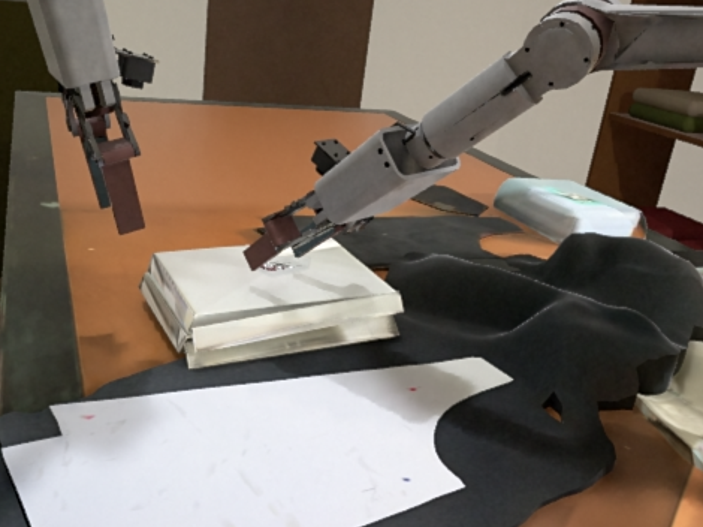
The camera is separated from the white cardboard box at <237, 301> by 672 mm.
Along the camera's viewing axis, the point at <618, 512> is 548 mm out.
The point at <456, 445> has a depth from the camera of 589 mm.
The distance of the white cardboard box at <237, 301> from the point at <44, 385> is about 176 mm.
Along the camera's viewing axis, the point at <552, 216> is 1160 mm out.
